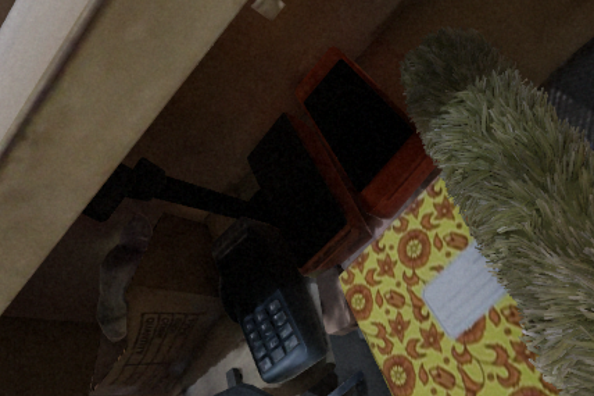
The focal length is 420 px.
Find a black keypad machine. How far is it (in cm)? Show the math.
Location: (278, 309)
Opposite edges: (238, 218), (300, 373)
Span in pixels = √((300 - 238)² + (373 - 218)²) = 167 px
Real span ≈ 17.3 cm
Distance = focal length · real span / span in pixels = 420 · 17.3 / 167 = 43.5 cm
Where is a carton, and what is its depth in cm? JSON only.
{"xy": [140, 311], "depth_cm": 47.2}
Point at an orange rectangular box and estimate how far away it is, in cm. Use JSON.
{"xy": [355, 117], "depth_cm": 41.9}
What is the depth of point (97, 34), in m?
0.142
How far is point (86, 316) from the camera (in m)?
0.723
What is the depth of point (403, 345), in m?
0.331
